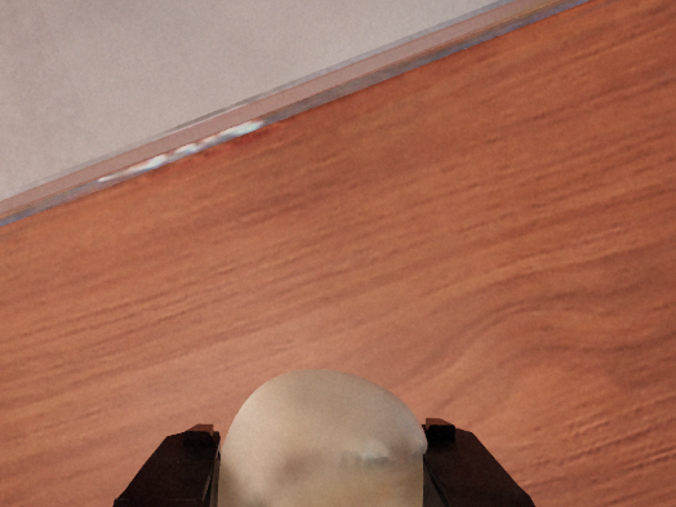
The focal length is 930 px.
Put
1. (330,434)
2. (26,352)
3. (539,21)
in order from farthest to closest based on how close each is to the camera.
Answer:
(26,352), (539,21), (330,434)

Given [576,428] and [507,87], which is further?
[576,428]

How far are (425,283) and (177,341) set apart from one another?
0.078 metres

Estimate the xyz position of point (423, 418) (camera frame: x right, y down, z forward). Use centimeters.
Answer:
(2.7, 5.2, 29.4)

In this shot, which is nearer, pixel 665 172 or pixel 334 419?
pixel 334 419

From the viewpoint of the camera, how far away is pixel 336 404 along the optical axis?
178 millimetres

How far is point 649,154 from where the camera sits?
10.78 inches

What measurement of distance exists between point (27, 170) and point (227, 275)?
30.51 inches

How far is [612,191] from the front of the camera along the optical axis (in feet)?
0.907

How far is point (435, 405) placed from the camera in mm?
293

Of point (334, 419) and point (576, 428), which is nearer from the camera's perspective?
point (334, 419)

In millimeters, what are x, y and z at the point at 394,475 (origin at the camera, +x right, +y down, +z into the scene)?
(10, 41, 172)

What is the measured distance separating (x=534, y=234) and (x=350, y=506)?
5.28 inches

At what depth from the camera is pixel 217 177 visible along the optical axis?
0.271 metres

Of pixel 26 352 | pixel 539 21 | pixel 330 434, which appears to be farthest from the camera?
pixel 26 352

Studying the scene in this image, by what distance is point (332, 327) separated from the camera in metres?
0.285

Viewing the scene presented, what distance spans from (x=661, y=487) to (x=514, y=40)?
0.151 m

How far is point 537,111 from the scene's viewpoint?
269 mm

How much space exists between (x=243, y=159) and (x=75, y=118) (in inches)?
29.77

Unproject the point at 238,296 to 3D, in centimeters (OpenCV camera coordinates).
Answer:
(-3.0, 1.3, 28.1)

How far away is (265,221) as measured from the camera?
27.5 centimetres

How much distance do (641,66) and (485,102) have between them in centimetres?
4.5

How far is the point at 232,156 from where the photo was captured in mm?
269
